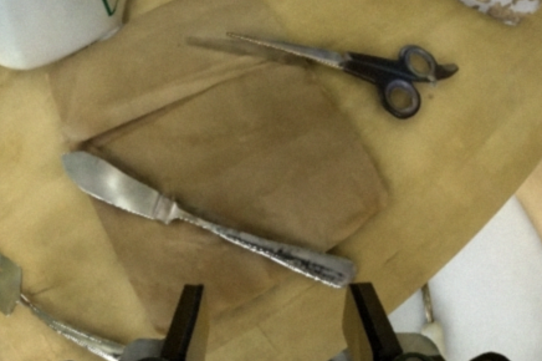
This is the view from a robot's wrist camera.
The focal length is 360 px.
Figure out the three-component gripper-frame offset to the brown paper at x=164, y=117. (in centimetres)
left: 6.9 centimetres, then up: 4.8 centimetres, then forward: 12.0 centimetres
Estimate how much forward motion is left before the fingertips come level with the black handled scissors at x=382, y=69. (in centimetres)
about 13.7 centimetres
What is the fingertip distance to the steel spreader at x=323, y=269 (centimetres)?
about 8.6 centimetres
Say the move that gets the fingers lined up with point x=459, y=173. (in centimetres)
right: 12.8 centimetres, then up: 1.3 centimetres
